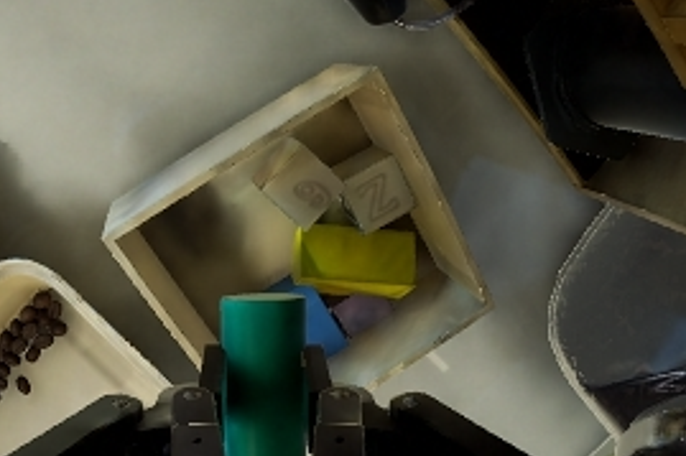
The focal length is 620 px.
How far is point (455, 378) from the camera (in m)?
0.362
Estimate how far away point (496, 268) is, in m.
0.347
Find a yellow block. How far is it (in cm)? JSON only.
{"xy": [365, 271], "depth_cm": 29.8}
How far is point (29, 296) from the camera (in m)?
0.304
